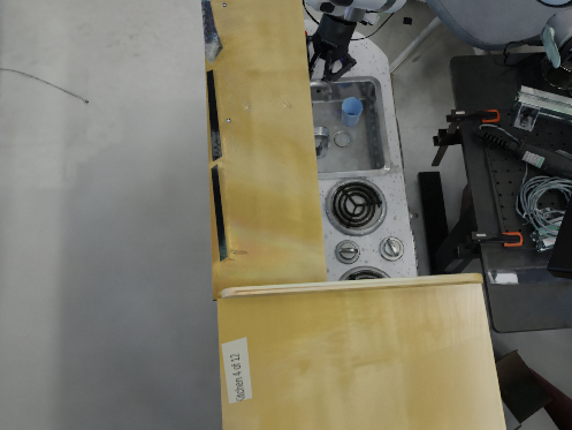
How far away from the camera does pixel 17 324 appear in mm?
2018

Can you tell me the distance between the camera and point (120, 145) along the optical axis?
2.212 metres

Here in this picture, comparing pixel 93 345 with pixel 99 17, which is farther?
pixel 99 17

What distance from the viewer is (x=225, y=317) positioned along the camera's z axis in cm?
101.7

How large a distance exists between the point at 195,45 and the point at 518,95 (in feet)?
4.018

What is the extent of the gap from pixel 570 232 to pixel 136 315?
4.524 feet

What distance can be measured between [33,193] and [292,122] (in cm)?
127.6

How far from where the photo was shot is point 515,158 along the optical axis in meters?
1.420

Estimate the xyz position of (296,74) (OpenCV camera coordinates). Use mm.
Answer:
(17, -233, 1178)

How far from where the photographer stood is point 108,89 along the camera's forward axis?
2.280 metres

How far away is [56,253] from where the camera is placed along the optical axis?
6.861ft

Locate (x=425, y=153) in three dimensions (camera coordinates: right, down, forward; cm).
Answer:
(43.5, -19.0, 221.0)

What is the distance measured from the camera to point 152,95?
2274mm

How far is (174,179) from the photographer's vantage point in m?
2.175

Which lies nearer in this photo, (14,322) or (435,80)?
(14,322)

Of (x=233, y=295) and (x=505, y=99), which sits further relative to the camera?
(x=505, y=99)

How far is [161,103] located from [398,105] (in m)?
0.758

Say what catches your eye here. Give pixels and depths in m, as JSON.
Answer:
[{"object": "blue cup", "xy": [353, 114], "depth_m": 1.700}]
